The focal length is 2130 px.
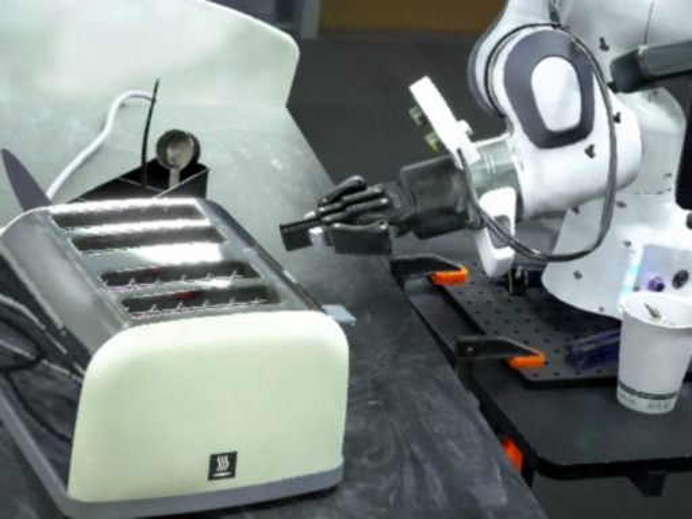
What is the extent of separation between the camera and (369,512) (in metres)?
1.82

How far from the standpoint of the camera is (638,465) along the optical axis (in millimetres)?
2151

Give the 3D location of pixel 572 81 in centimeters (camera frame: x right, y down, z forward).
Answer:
(21.4, -16.8, 200.9)

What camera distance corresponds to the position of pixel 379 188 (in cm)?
206.1

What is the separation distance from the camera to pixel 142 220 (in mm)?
1925

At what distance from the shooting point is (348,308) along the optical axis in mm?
2188

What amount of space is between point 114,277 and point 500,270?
1.396 feet

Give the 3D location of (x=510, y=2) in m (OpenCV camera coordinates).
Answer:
(0.164, -0.258, 2.130)

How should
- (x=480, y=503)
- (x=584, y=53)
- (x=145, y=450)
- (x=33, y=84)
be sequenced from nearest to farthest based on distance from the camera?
1. (x=145, y=450)
2. (x=480, y=503)
3. (x=584, y=53)
4. (x=33, y=84)

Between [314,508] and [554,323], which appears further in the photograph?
[554,323]

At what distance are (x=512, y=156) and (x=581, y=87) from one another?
93mm

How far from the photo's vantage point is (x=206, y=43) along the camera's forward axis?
3.06m

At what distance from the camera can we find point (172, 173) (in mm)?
2185

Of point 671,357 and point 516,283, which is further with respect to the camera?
point 516,283

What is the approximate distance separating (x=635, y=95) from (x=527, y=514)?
600 mm

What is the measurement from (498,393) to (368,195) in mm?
312

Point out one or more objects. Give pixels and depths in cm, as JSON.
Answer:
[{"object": "white power cable", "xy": [112, 110], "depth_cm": 255.3}, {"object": "cream chrome toaster", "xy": [138, 357], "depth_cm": 169.2}]

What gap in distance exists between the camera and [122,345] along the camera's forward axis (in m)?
1.69
